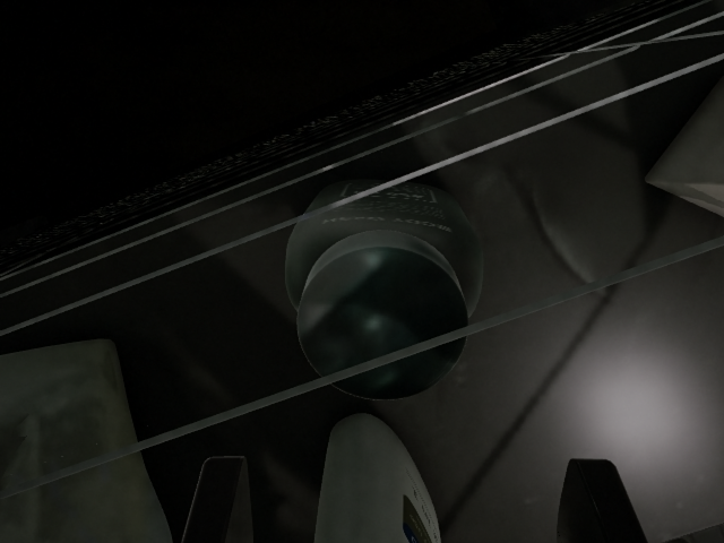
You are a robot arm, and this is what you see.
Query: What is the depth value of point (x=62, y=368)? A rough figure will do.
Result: ~0.28 m
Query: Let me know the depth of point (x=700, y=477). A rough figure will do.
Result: ~0.32 m
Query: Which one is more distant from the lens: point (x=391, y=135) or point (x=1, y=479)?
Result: point (x=391, y=135)
